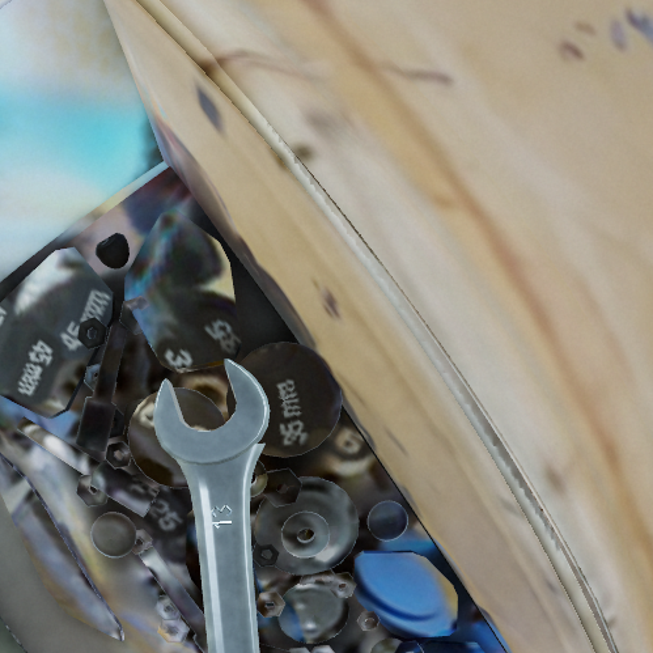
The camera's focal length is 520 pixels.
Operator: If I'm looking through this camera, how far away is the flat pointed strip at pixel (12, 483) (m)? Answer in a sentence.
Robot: Measured from the camera, the flat pointed strip at pixel (12, 483) is 0.153 m away.
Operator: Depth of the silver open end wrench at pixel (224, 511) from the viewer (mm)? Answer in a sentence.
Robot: The estimated depth of the silver open end wrench at pixel (224, 511) from the camera is 109 mm.
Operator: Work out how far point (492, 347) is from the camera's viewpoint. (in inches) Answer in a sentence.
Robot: In camera coordinates, point (492, 347) has a depth of 3.5 in.
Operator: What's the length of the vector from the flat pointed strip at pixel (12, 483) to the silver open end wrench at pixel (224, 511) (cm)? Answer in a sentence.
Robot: The actual distance between the flat pointed strip at pixel (12, 483) and the silver open end wrench at pixel (224, 511) is close to 9.9 cm.
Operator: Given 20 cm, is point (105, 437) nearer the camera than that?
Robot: Yes
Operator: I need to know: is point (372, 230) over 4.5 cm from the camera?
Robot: Yes
